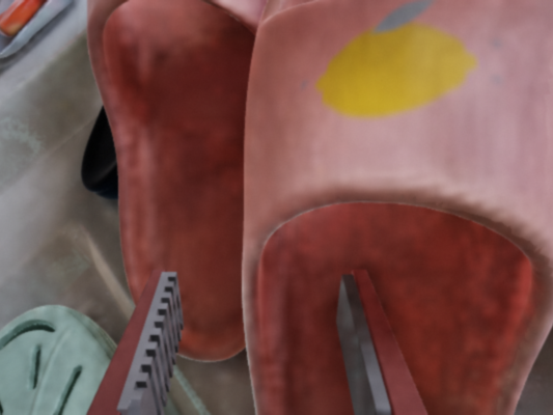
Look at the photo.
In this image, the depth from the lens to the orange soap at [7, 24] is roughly 33 cm.
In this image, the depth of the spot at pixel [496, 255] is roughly 14 cm.
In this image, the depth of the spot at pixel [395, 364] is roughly 9 cm.
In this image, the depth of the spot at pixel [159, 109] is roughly 22 cm.
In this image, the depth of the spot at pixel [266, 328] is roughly 15 cm.
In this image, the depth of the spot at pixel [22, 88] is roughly 32 cm.
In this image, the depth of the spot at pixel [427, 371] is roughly 14 cm.
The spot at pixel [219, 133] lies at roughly 22 cm from the camera.
